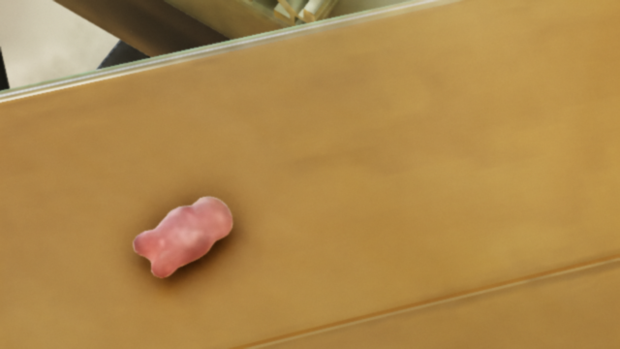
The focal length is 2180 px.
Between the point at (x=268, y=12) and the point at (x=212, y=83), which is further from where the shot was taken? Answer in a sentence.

Of the point at (x=212, y=83) and the point at (x=268, y=12), the more distant from the viewpoint is the point at (x=268, y=12).

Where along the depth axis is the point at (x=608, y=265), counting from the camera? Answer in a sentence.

The camera is separated from the point at (x=608, y=265) by 53.3 cm.

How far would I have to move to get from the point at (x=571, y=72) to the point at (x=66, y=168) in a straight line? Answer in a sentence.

The point at (x=571, y=72) and the point at (x=66, y=168) are 13.0 cm apart.

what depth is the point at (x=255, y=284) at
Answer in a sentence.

The distance from the camera to the point at (x=255, y=284) is 53.0 cm.

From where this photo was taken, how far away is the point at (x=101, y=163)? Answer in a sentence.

From the lens, the point at (x=101, y=163) is about 54.4 cm away.

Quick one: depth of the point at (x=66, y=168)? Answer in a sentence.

Judging by eye, the point at (x=66, y=168) is 54.3 cm from the camera.

